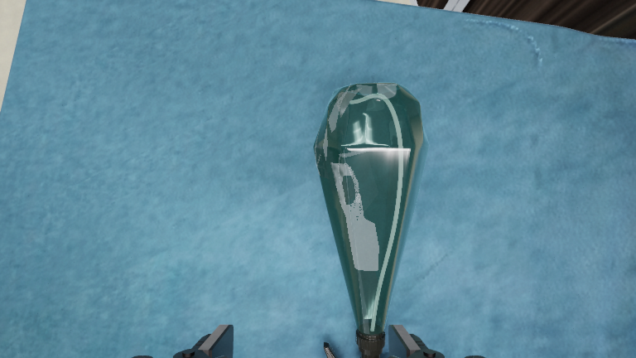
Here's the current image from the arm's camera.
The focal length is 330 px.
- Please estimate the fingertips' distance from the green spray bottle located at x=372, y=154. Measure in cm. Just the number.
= 14.4
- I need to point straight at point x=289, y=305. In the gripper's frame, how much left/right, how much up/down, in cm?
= left 2.7; down 2.8
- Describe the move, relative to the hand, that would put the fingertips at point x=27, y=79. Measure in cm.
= left 33.1; up 22.3; forward 17.1
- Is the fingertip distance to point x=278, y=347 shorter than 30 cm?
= yes
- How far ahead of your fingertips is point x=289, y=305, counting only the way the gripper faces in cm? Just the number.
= 17.1
